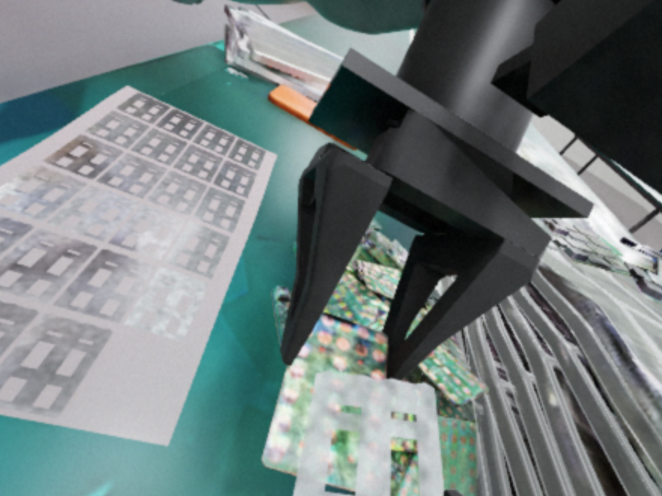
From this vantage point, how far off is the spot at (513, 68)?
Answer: 99mm
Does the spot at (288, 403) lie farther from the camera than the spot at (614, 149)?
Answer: yep
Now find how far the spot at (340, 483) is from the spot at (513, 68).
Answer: 132mm
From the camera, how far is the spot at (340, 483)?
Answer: 115mm
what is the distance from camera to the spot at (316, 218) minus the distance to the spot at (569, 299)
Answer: -158mm
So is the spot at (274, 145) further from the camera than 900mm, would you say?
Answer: nope
